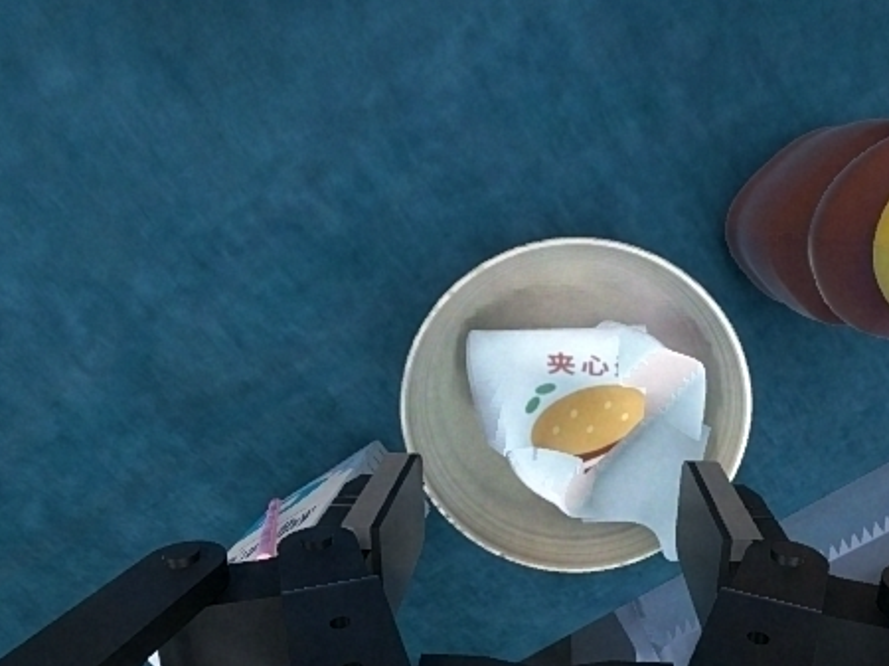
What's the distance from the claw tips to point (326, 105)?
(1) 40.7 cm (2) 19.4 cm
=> 2
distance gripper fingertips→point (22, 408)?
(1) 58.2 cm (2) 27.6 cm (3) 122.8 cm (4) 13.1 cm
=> 2
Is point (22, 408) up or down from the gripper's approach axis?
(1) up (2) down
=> 2
